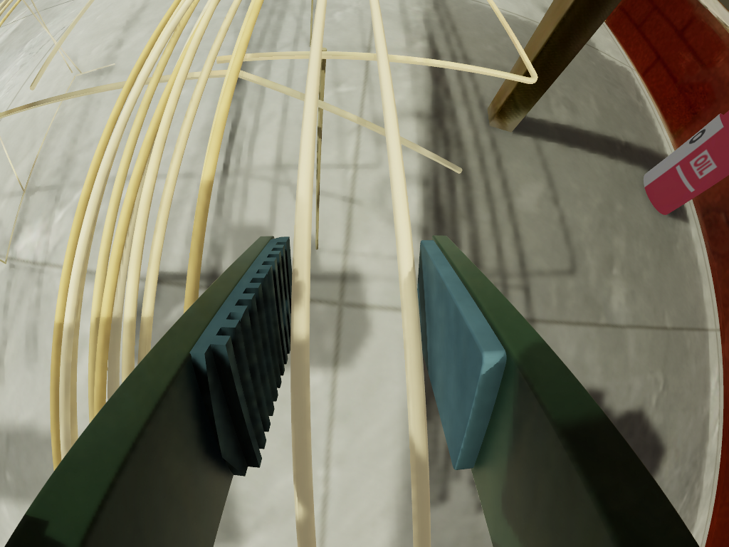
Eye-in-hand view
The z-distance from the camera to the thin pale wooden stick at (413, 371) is 67 millimeters.
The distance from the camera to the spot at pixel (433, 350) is 65 millimeters.
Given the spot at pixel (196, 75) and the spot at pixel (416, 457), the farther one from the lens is the spot at pixel (196, 75).
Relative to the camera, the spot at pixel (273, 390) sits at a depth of 61 millimeters.
